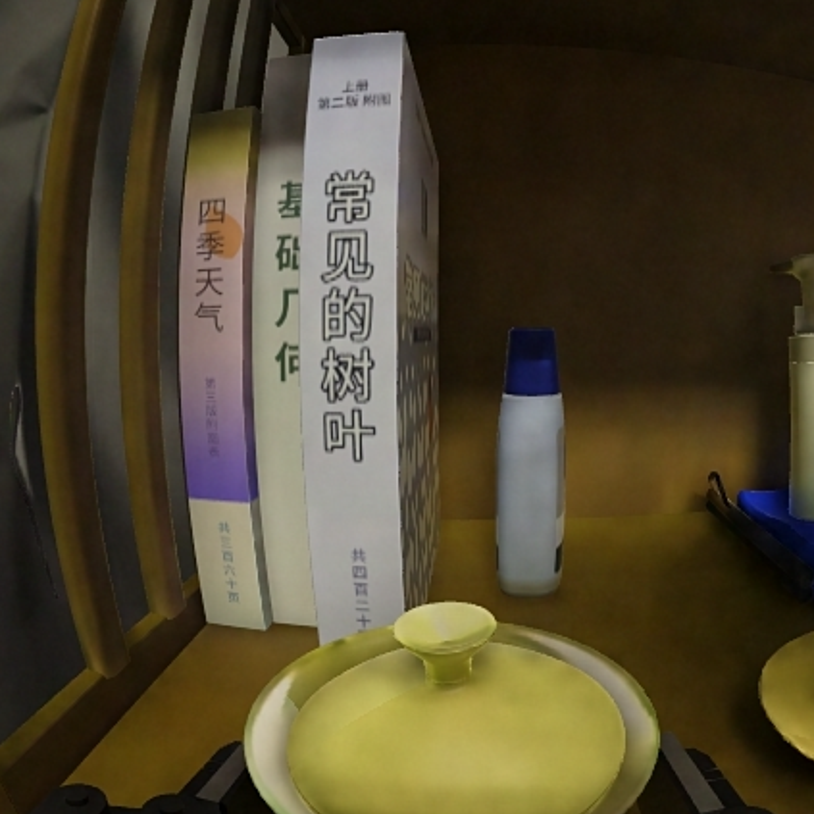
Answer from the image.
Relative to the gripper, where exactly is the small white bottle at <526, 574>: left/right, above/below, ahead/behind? 0.026 metres to the right, then 0.015 metres up, then 0.151 metres forward
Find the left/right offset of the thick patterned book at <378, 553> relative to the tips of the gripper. 0.033 metres to the left
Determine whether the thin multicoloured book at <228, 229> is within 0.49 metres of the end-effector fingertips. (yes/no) yes
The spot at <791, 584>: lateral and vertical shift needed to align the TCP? 0.164 metres to the right, then 0.004 metres up
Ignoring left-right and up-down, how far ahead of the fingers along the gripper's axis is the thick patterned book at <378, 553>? 0.069 metres
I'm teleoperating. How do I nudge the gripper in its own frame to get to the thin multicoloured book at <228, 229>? 0.102 metres to the left, then 0.168 metres up, then 0.076 metres forward
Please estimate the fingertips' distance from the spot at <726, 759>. 0.090 metres
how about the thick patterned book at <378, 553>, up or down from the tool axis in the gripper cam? up
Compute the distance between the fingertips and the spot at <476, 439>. 0.282 metres
